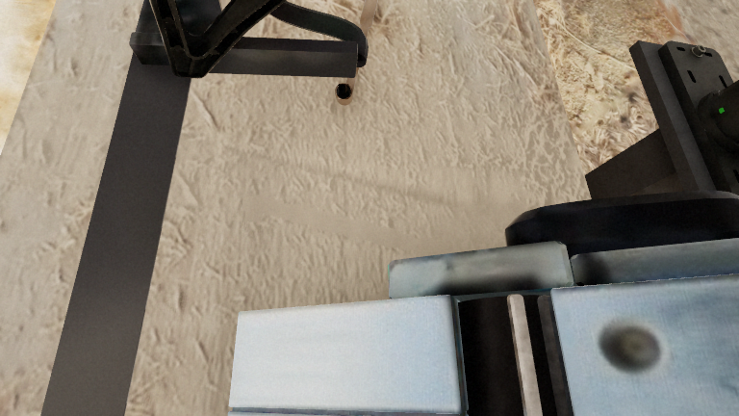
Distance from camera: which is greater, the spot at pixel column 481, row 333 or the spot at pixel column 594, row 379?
the spot at pixel column 481, row 333
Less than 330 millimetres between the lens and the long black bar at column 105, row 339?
yes
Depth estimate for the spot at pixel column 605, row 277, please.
about 125 millimetres
